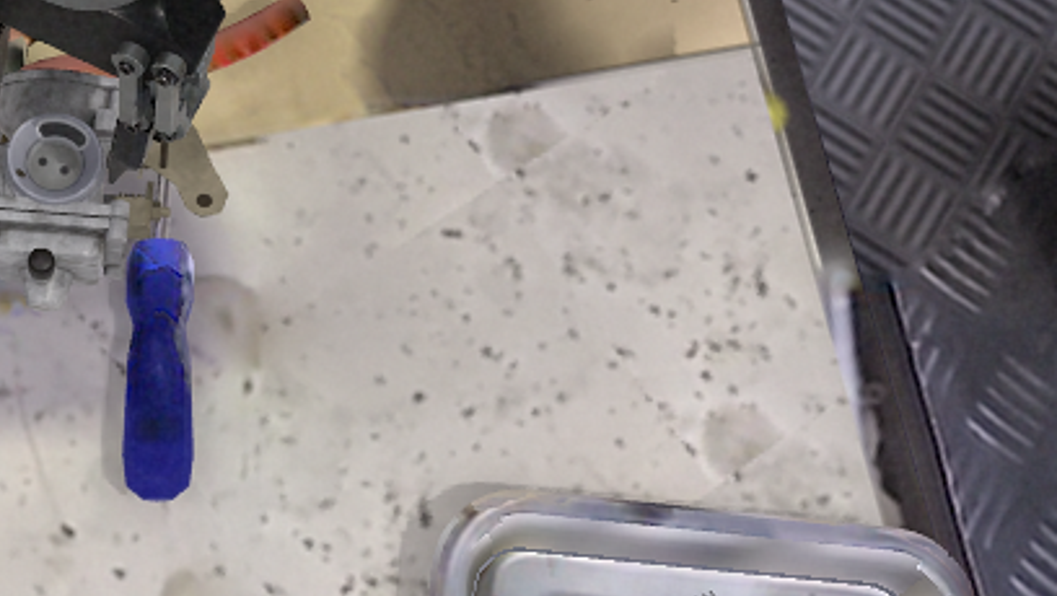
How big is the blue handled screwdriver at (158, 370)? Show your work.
True size: about 11.1 cm
Edge pixels: (158, 222), (158, 502)
Size in the image = 502 - 222 = 280 px
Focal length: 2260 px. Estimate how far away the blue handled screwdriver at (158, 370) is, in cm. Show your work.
Depth = focal length * true size / size in the image = 2260 * 11.1 / 280 = 89.6 cm
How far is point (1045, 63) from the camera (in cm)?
96.6
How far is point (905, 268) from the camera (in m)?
0.93
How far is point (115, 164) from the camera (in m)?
0.79
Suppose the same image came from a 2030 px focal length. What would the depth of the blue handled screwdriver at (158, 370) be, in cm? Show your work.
Depth = focal length * true size / size in the image = 2030 * 11.1 / 280 = 80.5 cm
